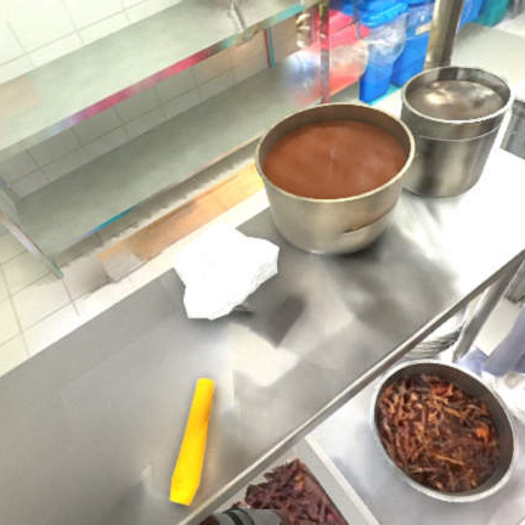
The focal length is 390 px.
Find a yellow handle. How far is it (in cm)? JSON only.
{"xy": [191, 479], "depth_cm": 34.1}
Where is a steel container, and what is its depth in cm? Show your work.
Pixel: (455, 152)
Opposite edges: (457, 65), (457, 195)
Size in the image = 195 - 65 = 130 px
Actual size ≈ 15.7 cm
Depth = focal length × actual size / size in the image = 390 × 15.7 / 130 = 47.1 cm
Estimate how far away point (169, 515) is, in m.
0.35
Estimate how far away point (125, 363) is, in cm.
44.4
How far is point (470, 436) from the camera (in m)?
0.70
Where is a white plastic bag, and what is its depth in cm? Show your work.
Pixel: (220, 286)
Opposite edges: (183, 299), (258, 238)
Size in the image = √((258 - 183)² + (299 - 238)²) = 97 px
Actual size ≈ 11.3 cm
Depth = focal length × actual size / size in the image = 390 × 11.3 / 97 = 45.4 cm
